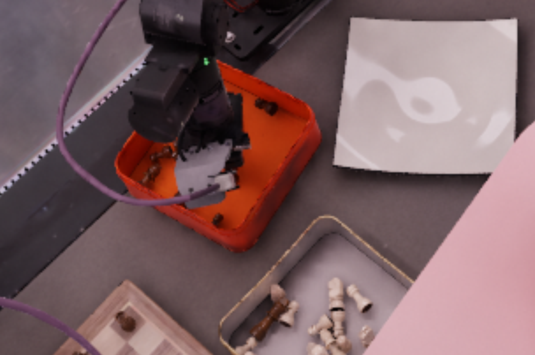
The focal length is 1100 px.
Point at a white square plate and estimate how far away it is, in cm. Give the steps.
Position in the image: (419, 111)
Opposite edges: (341, 95), (517, 98)
Span in pixels = sqrt((517 - 341)^2 + (98 - 95)^2) = 176 px
Physical span ≈ 21.2 cm
Distance from the camera = focal length * physical span / span in pixels = 1100 * 21.2 / 176 = 132.5 cm
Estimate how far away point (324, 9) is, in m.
1.434
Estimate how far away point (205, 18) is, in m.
1.111
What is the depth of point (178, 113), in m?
1.113
